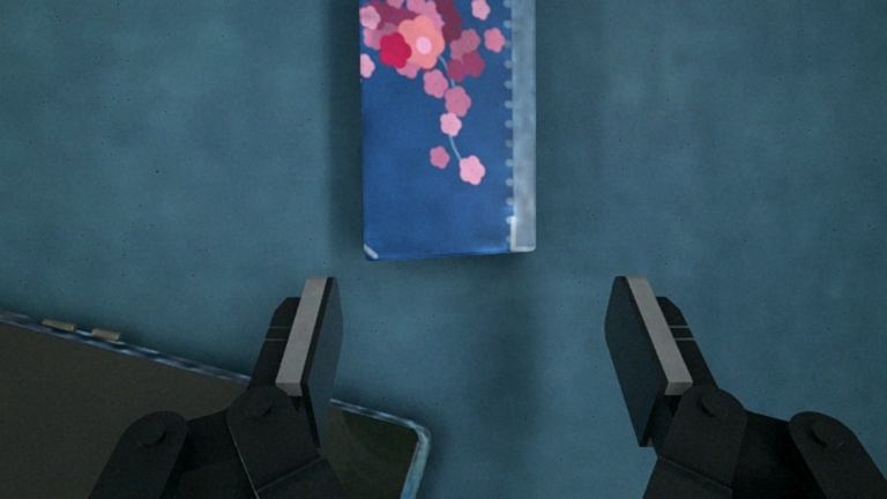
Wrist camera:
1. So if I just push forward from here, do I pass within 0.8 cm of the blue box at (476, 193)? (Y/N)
N
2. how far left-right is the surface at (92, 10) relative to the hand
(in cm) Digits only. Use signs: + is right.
-12.1
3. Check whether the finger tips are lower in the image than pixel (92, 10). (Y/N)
Y
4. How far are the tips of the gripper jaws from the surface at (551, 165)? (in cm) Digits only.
6.9
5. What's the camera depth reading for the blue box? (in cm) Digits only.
16.4
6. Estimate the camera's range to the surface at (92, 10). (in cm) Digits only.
18.8
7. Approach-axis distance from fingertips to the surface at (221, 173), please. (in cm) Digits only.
5.3
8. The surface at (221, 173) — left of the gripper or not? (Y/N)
Y
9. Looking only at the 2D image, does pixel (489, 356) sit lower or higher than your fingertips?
lower
